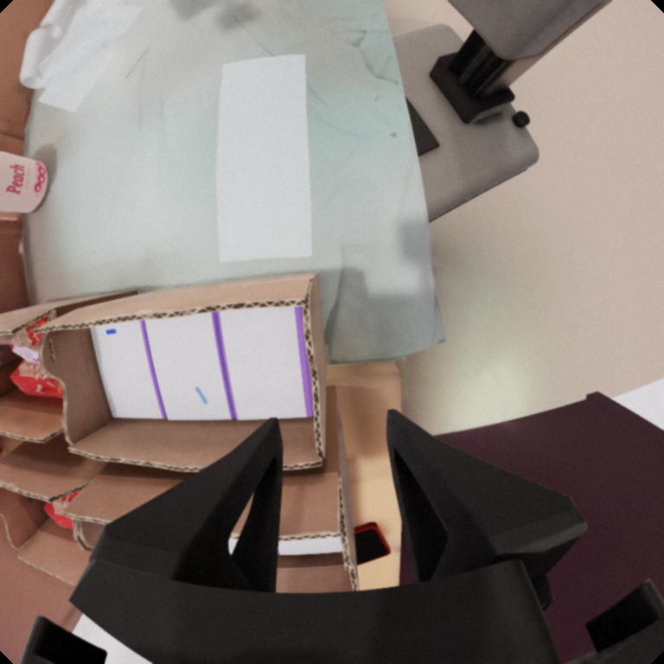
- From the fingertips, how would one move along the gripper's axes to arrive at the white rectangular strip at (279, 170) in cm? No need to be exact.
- left by 5 cm; up by 11 cm; forward by 27 cm
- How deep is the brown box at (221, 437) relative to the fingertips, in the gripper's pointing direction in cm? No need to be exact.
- 8 cm
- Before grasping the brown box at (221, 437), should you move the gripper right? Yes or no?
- no
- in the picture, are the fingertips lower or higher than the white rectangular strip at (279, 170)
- lower
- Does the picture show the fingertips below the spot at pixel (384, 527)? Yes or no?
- no
